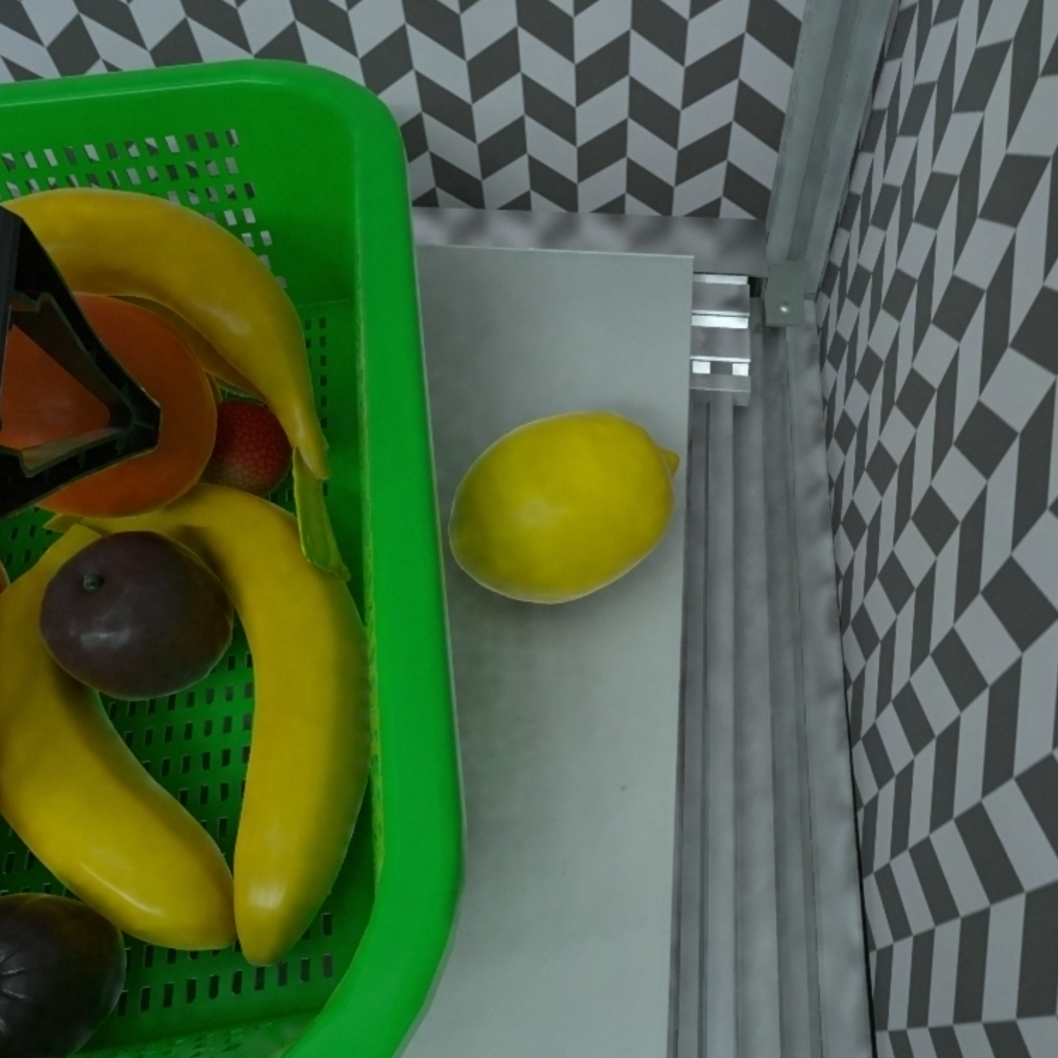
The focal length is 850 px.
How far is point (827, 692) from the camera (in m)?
0.34
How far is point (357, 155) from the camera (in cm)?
30.3
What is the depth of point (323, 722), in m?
0.25
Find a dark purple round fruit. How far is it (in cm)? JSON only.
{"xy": [130, 627], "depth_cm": 25.4}
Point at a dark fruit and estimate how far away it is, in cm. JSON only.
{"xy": [66, 976], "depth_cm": 22.0}
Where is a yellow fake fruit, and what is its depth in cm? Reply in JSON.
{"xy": [582, 509], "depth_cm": 27.6}
